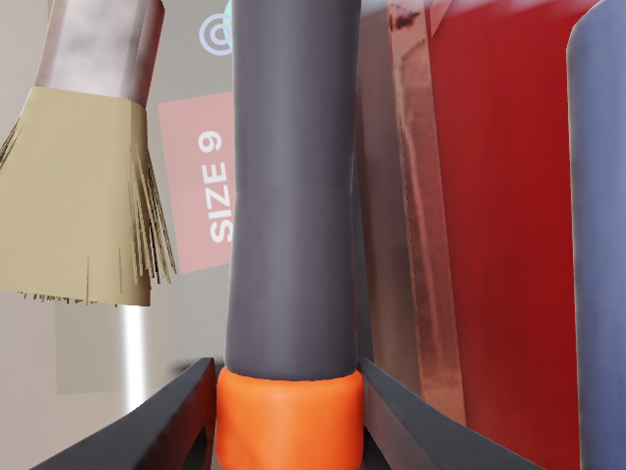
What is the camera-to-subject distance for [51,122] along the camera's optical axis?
9.3 centimetres

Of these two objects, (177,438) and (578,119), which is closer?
(177,438)

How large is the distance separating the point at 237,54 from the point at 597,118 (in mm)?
75

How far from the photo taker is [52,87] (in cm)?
9.4

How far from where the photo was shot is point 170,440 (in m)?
0.062

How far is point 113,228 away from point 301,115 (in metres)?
0.046

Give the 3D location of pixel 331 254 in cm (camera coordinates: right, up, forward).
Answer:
(0.3, -0.4, 8.1)

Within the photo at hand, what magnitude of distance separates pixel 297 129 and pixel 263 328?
1.42 inches

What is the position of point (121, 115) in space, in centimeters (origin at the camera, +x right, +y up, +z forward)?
(-4.2, 2.6, 9.5)

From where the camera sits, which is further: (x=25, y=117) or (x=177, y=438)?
(x=25, y=117)

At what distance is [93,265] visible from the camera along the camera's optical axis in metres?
0.090

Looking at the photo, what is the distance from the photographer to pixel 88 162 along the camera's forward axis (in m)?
0.092

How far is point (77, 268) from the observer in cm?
8.9

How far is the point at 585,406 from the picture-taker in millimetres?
97

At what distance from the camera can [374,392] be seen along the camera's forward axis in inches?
3.06

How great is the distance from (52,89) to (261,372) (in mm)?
75

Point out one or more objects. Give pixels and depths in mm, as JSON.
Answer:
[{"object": "flat brush", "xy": [68, 244], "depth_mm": 90}, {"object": "blue cylinder", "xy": [619, 194], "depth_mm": 93}]
